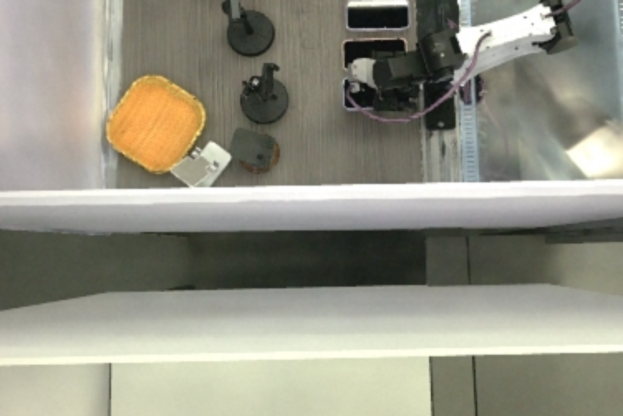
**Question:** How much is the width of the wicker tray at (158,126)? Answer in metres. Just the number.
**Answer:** 0.20

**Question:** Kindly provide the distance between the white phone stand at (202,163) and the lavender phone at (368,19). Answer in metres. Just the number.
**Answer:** 0.51

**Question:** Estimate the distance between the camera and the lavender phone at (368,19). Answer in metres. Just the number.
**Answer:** 1.55

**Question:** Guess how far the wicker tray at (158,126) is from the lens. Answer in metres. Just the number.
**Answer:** 1.54

